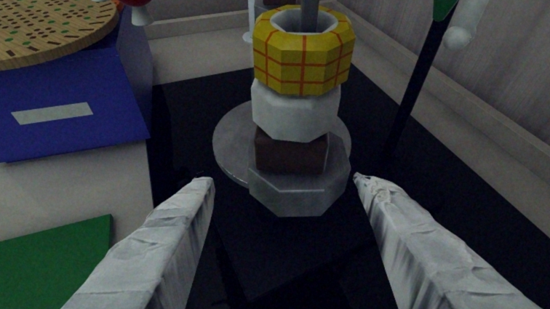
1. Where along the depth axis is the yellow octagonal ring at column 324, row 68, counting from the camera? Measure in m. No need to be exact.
0.08 m
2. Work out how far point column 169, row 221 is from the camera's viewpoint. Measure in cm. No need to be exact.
8 cm
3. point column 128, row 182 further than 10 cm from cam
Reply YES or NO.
YES
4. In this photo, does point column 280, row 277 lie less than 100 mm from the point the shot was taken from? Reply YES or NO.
NO
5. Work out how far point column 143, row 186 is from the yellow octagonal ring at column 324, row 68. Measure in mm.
290 mm
